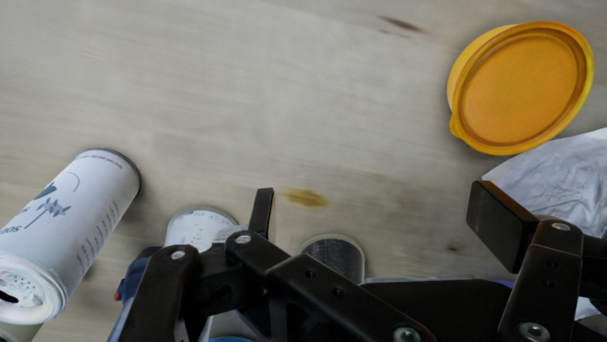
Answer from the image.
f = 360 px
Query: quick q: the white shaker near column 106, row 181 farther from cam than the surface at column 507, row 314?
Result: Yes.
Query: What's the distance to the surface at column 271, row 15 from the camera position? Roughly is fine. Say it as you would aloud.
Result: Twenty-two centimetres.
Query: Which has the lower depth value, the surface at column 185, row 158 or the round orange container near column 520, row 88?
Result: The round orange container near column 520, row 88.
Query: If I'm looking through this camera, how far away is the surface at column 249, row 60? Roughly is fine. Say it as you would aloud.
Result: Twenty-three centimetres.
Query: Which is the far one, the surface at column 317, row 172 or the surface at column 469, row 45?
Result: The surface at column 317, row 172.
